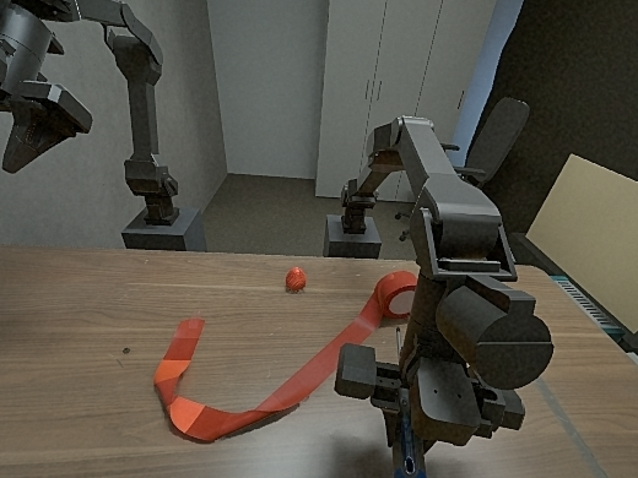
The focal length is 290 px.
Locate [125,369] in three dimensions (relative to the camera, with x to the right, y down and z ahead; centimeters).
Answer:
(-27.5, 19.1, 44.8)

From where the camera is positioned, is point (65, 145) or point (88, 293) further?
point (65, 145)

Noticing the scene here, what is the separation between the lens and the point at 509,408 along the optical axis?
10.48 inches

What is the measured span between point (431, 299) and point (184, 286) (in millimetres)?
491

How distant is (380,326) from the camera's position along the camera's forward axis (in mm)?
535

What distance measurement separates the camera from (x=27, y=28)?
37.7 centimetres

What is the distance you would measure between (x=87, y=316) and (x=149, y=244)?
26.1cm

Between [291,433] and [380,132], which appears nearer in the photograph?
[291,433]

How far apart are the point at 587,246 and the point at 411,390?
202.9 cm

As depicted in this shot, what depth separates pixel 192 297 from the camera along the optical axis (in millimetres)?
572

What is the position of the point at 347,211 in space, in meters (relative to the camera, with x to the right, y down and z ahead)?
(0.085, -0.072, 0.777)

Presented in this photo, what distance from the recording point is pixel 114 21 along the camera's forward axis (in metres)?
0.54

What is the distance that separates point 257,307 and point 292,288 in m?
0.08

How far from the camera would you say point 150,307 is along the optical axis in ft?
1.80

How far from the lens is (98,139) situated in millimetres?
1289

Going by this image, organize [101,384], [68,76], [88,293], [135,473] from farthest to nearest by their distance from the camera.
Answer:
[68,76], [88,293], [101,384], [135,473]

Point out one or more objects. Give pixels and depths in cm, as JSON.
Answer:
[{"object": "red ribbon", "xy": [399, 288], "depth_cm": 50.4}]

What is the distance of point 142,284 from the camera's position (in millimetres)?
592
